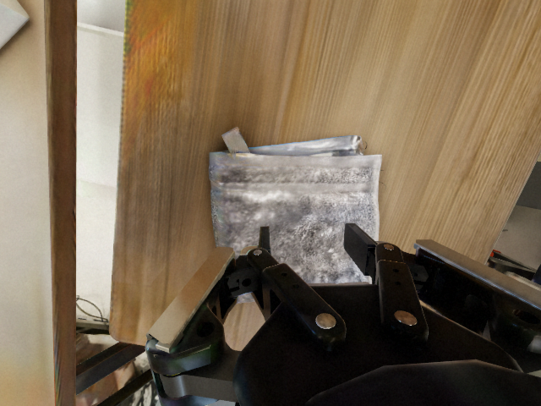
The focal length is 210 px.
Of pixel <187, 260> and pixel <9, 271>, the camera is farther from pixel <187, 260>.
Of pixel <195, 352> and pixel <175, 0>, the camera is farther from pixel <175, 0>.
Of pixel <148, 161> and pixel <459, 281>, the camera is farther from pixel <148, 161>.
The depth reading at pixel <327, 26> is 8.0 in.
